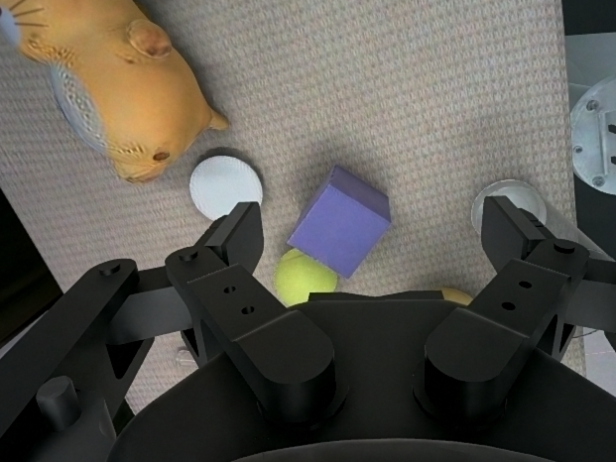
How far ahead along the tool axis is the orange plush toy seen at (x=82, y=41) from the TCP? -> Approx. 0.168 m
How far ahead along the tool axis is the purple cube seen at (x=345, y=209) from the TCP? -> Approx. 0.174 m
How far ahead along the tool axis is the point at (x=156, y=59) from the TCP? -> Approx. 0.176 m
How far ahead along the tool axis is the point at (x=367, y=244) from the TCP? -> Approx. 0.174 m
How far ahead along the tool axis is the point at (x=33, y=37) from the TCP? -> Approx. 0.165 m
Up or down in my own frame, to aim at the orange plush toy seen at (x=82, y=41)? -> Up
How far up or down in the gripper frame must the TCP shift to be aligned with the point at (x=33, y=37)? -> 0.070 m up
